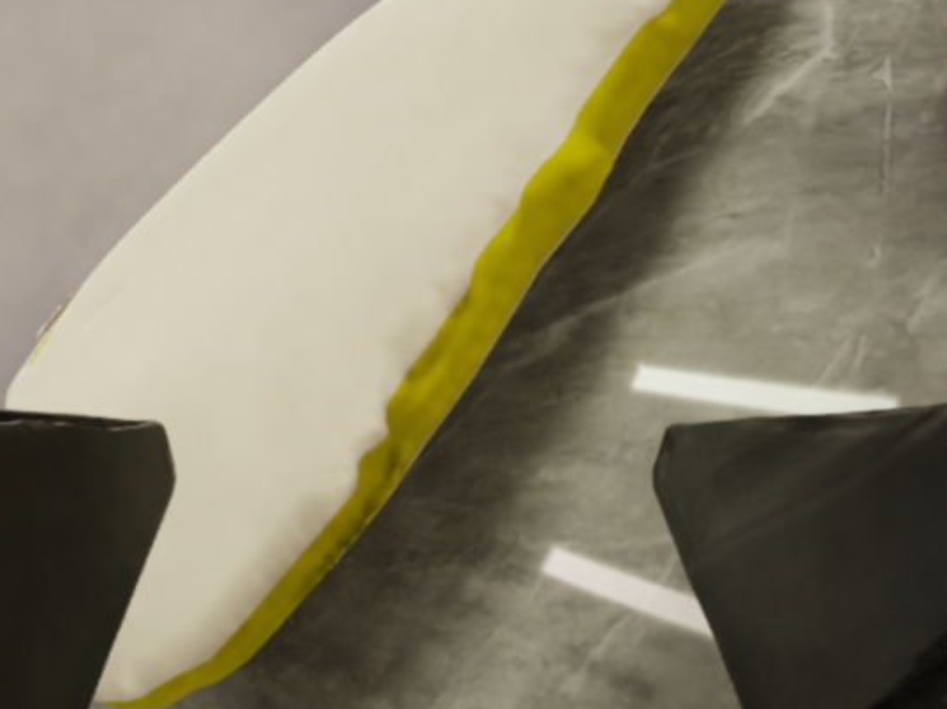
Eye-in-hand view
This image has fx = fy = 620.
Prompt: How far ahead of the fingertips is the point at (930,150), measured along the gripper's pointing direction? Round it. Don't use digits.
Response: Ten centimetres.

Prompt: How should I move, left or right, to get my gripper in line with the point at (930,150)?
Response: Right.

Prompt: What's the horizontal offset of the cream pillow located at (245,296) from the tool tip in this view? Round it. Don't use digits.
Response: Left six centimetres.

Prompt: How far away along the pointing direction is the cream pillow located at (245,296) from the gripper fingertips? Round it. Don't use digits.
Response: Eleven centimetres.

